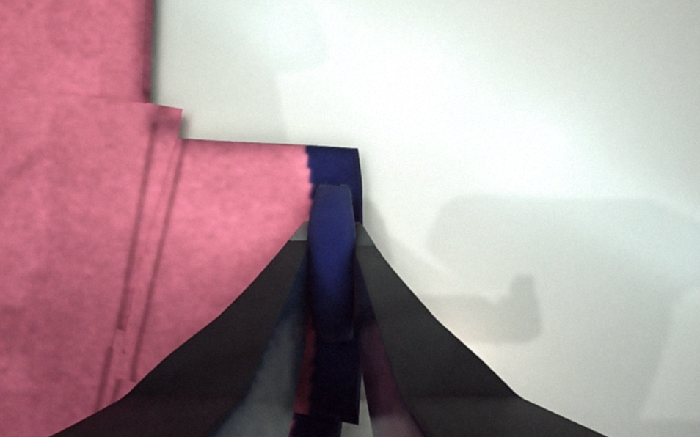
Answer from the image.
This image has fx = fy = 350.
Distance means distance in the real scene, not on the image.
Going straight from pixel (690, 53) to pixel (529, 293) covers 0.09 m.
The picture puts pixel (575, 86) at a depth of 0.11 m.
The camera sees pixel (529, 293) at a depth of 0.11 m.
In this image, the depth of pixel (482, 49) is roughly 0.11 m.
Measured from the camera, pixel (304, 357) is 0.10 m away.
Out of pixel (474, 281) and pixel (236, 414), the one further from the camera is pixel (474, 281).
